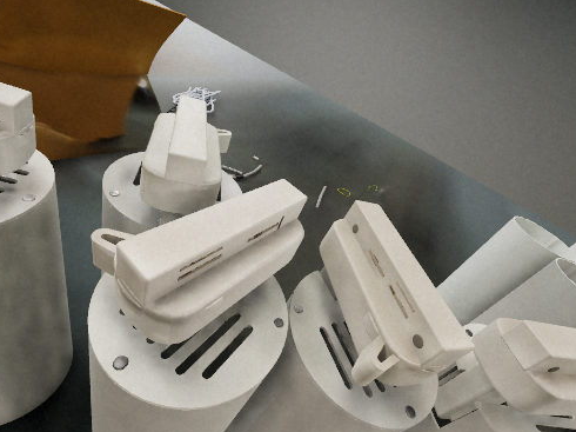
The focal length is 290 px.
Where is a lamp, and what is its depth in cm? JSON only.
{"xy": [155, 373], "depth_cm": 10.2}
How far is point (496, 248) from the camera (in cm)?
40.8
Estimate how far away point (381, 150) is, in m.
1.109
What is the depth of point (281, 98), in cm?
113.8
